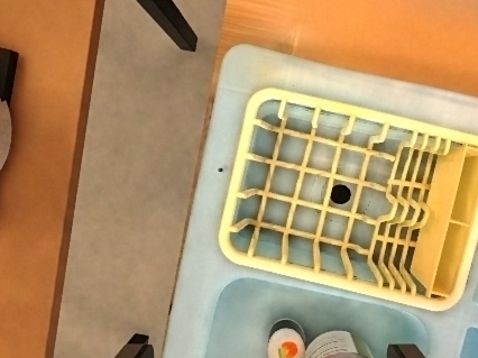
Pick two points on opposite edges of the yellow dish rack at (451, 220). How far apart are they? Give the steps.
Actual span ≈ 13.0 cm
Opposite edges: (335, 287), (377, 111)
Apparent span = √((377 - 335)² + (287 - 111)²) = 181 px
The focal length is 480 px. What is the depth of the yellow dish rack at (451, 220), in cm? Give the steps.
Depth = focal length × actual span / apparent span = 480 × 13.0 / 181 = 34.5 cm
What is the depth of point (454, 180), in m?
0.349
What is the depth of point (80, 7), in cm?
45.6
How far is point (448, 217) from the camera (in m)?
0.348
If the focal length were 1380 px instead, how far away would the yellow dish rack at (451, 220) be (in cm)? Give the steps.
Depth = focal length × actual span / apparent span = 1380 × 13.0 / 181 = 99.1 cm
